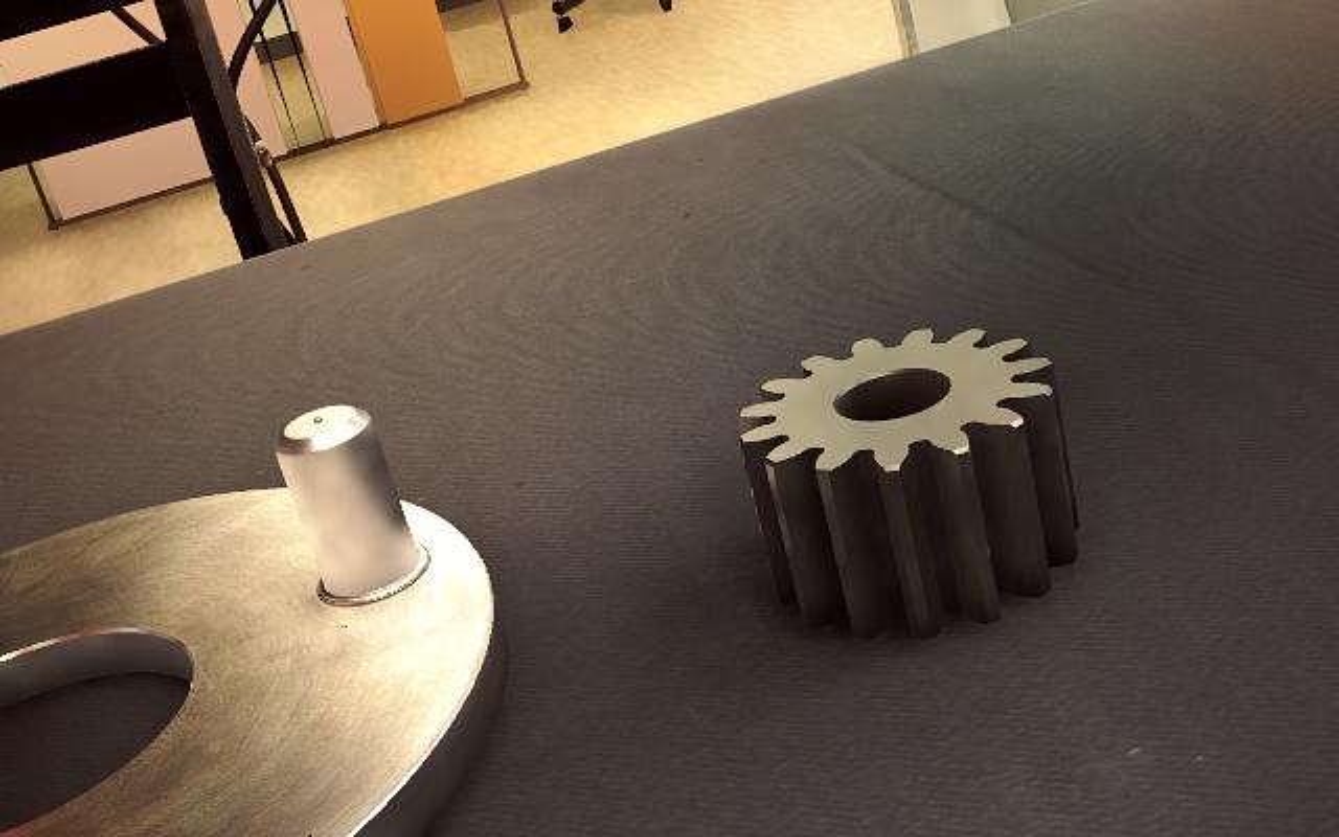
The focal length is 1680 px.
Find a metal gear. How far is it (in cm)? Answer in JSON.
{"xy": [927, 453], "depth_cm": 20.8}
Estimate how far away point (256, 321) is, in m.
0.41
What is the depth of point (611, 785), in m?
0.20
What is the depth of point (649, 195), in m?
0.43
